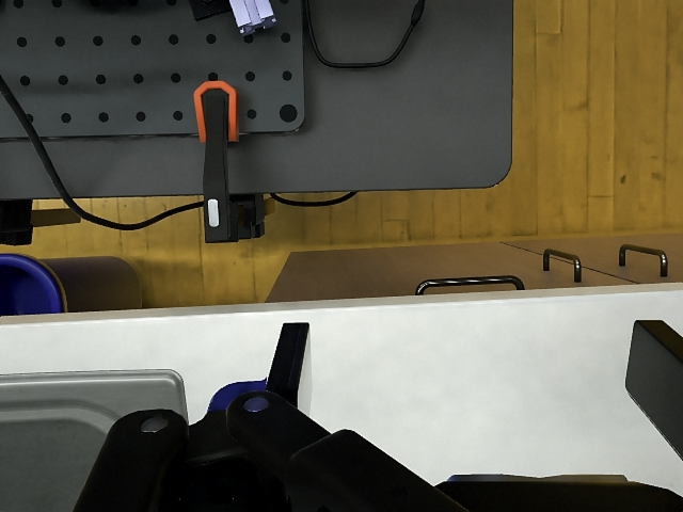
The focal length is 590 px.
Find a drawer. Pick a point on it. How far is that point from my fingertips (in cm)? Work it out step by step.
Where the fingertips would meet: pixel (459, 332), depth ≈ 17.2 cm
Drawer: pixel (494, 281), depth ≈ 58.0 cm
Forward = object depth - fingertip depth = 58.0 - 17.2 = 40.8 cm
Right of the fingertips ≈ 11.6 cm
Down from the fingertips ≈ 0.2 cm
Straight-line distance = √(forward² + right² + down²) = √(40.8² + 11.6² + 0.2²) = 42.4 cm
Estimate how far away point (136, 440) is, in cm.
10.4
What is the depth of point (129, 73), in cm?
40.2
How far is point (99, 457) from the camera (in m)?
0.100
